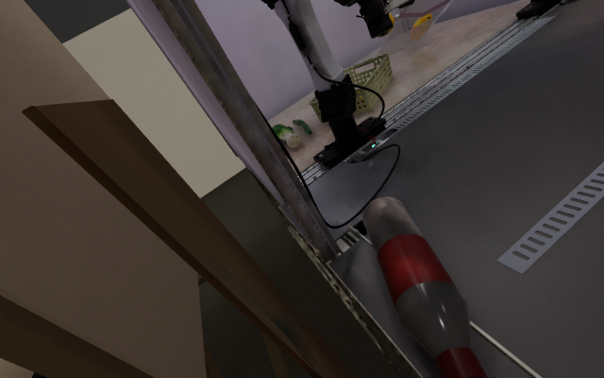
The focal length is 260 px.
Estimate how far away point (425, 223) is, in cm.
36.7
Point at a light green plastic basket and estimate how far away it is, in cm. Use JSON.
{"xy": [383, 80], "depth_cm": 86.3}
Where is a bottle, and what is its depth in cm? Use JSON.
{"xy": [444, 307], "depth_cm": 21.7}
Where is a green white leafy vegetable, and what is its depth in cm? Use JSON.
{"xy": [286, 130], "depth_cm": 90.3}
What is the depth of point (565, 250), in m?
0.26
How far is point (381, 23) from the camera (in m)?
0.76
